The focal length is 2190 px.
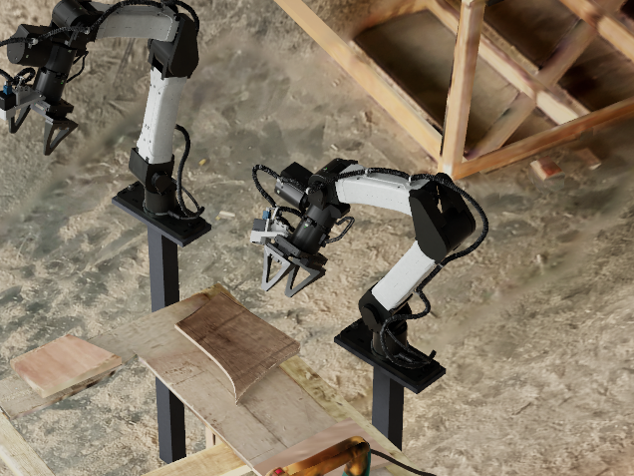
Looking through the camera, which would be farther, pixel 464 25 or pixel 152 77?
pixel 464 25

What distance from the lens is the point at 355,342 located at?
4.091m

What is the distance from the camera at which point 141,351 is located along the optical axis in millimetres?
4020

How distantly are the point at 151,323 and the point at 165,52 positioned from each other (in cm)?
52.1

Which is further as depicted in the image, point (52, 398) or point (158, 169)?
point (158, 169)

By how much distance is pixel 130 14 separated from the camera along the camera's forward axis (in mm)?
4068

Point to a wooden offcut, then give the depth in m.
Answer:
(65, 355), 3.989 m

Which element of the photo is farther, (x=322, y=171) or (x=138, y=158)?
(x=138, y=158)

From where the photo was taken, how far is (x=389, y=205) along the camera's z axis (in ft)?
12.608

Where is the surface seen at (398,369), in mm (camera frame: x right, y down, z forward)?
(149, 242, 4032)

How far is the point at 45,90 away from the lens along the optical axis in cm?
403.9

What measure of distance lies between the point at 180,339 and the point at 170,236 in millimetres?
368

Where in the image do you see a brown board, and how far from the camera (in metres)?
(247, 347), 4.010 metres

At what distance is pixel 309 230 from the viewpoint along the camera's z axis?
3972 millimetres

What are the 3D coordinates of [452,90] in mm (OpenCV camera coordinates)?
(336, -367, 5449)

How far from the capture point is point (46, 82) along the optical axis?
158.84 inches

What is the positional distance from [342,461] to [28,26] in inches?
41.04

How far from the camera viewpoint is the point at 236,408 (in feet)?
12.790

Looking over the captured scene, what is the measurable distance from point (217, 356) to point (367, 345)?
29.0 cm
